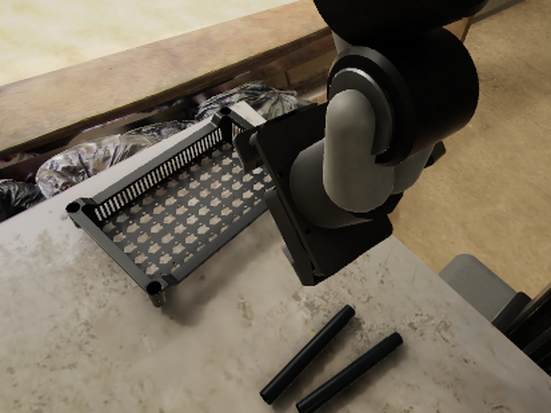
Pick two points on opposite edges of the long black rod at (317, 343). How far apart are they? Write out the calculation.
True size ≈ 13.7 cm
Endpoints: (264, 399), (352, 308)
Size in the image = √((352 - 264)² + (399 - 308)²) = 127 px
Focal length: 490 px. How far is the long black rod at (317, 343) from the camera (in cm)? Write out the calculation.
Distance = focal length · true size / size in the image = 490 · 13.7 / 127 = 52.9 cm
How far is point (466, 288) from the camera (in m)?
1.121
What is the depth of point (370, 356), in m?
0.529
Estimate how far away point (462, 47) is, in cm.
22.2
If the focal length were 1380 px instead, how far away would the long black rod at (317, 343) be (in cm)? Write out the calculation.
Distance = focal length · true size / size in the image = 1380 · 13.7 / 127 = 148.9 cm
